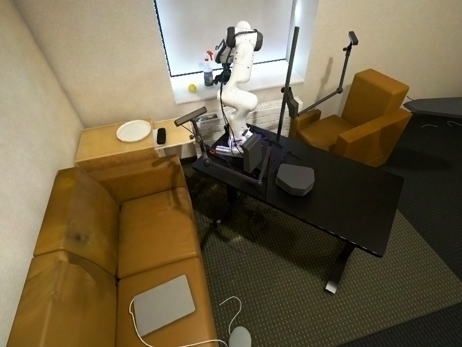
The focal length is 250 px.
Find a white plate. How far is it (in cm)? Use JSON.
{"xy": [126, 134], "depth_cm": 195.3}
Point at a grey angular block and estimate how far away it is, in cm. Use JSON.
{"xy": [298, 182], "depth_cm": 142.9}
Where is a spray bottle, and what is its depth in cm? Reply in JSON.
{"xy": [208, 79], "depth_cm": 225.5}
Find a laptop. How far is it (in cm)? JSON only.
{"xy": [148, 309], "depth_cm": 134.5}
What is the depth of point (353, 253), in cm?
199.1
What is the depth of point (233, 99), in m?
1.446
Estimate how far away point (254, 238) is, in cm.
212.0
